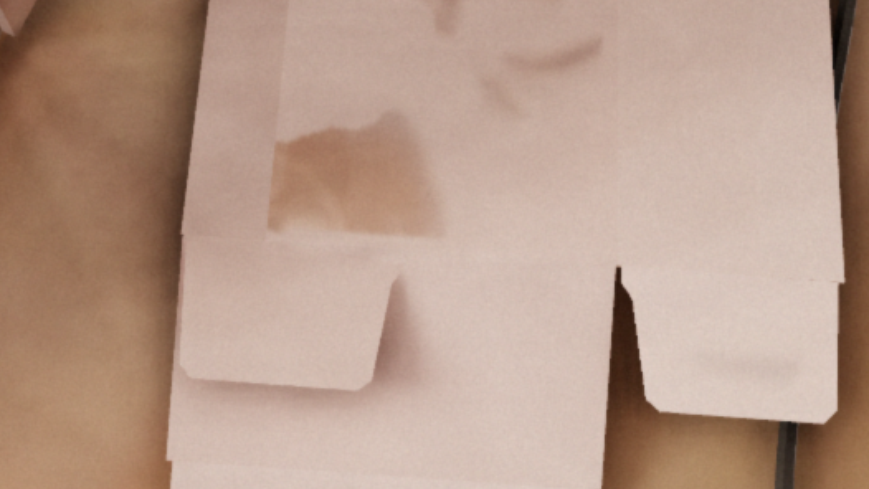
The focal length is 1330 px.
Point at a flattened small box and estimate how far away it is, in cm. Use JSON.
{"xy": [438, 86], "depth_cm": 26.1}
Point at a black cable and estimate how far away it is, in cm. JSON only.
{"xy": [845, 37], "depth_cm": 27.0}
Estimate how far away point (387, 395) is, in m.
0.249
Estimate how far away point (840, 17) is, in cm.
27.2
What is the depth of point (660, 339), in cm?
24.5
